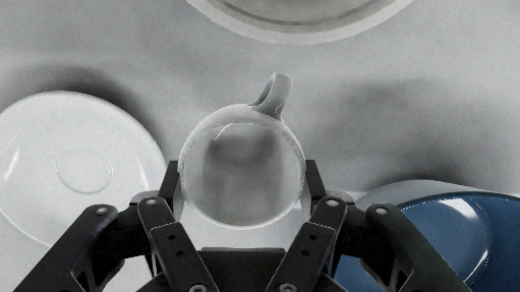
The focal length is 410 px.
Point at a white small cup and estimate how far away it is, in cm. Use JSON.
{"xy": [250, 155], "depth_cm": 24.1}
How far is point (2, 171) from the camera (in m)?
0.270
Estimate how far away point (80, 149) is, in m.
0.273
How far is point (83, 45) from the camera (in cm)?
25.0
